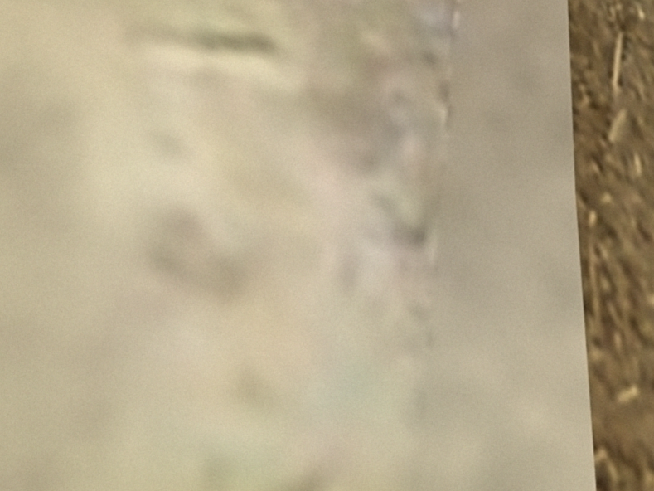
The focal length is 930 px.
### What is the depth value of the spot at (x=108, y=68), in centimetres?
21.3 centimetres

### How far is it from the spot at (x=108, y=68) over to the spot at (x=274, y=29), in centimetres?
4.4 centimetres

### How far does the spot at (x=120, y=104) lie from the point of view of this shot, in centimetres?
21.1 centimetres

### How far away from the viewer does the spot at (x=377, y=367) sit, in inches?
8.2 inches

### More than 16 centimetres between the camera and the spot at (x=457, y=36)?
yes

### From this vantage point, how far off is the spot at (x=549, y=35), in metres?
0.259 metres

